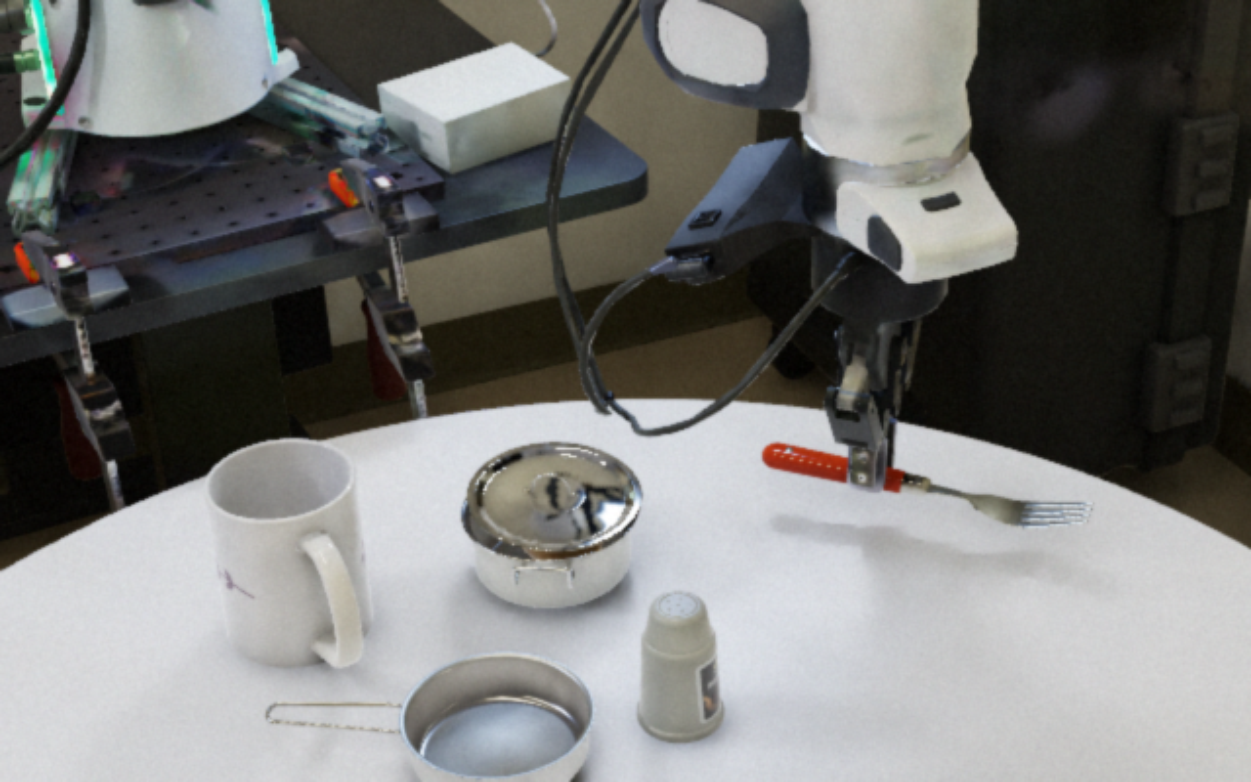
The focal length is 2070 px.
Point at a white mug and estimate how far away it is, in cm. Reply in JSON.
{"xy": [264, 585], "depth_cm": 109.4}
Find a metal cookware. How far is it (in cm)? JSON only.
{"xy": [515, 493], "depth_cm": 117.2}
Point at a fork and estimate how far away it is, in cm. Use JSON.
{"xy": [900, 481], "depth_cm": 120.1}
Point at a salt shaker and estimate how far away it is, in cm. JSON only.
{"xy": [689, 691], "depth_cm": 104.5}
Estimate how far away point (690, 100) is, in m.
2.76
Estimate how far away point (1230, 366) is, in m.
2.58
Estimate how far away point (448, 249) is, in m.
1.33
